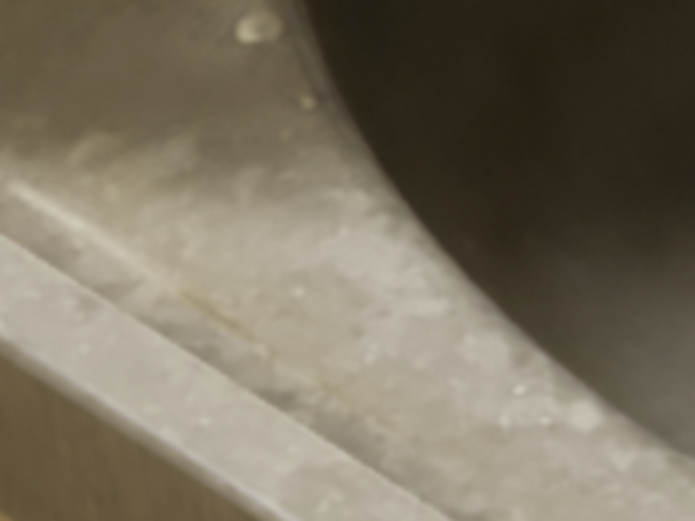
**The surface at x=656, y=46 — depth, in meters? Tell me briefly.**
1.65 metres, roughly.

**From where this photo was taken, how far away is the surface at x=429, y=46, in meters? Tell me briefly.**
Roughly 1.59 metres from the viewpoint.

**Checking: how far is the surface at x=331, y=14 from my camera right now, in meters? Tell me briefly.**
Around 1.55 metres.

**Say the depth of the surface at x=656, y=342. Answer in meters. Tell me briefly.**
Roughly 1.61 metres.

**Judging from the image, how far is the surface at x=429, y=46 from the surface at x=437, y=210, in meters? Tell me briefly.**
My estimate is 0.04 metres.

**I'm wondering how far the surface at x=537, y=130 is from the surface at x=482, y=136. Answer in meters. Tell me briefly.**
Estimated: 0.02 metres.

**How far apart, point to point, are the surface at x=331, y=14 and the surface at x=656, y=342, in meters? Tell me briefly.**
That's roughly 0.12 metres.

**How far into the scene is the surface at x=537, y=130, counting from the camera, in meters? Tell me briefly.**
I'd estimate 1.62 metres.

